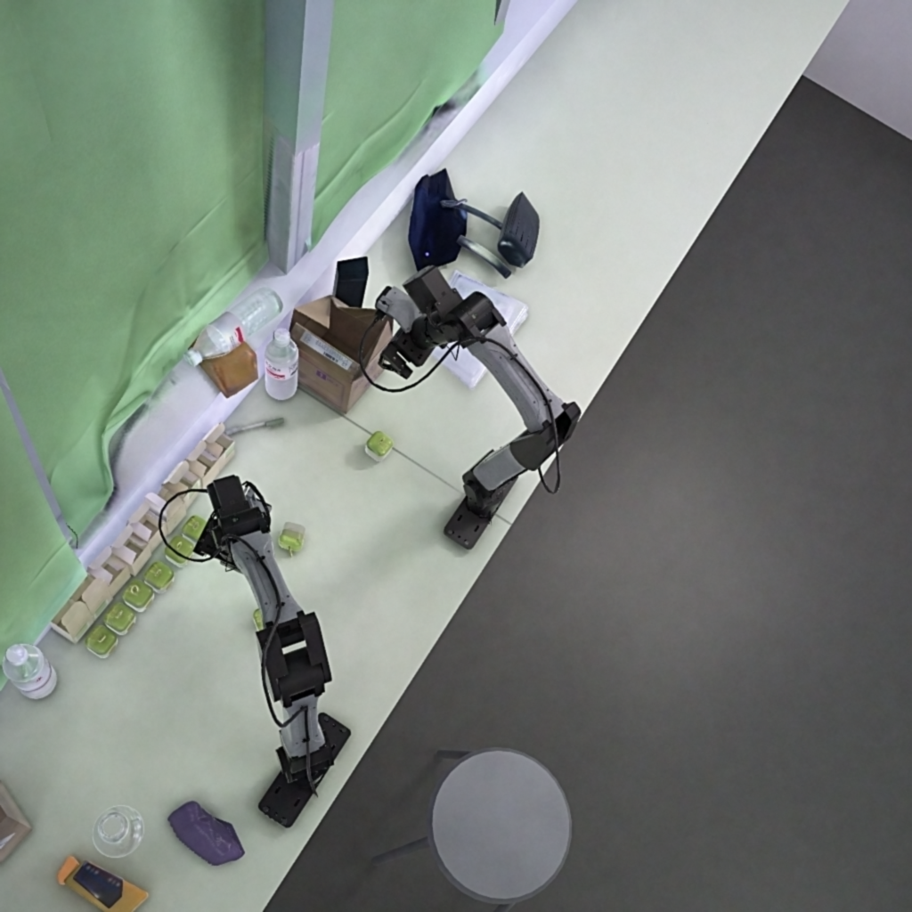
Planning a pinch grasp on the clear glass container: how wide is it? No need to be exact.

Best guess: 8 centimetres.

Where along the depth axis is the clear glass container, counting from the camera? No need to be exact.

Looks like 173 centimetres.

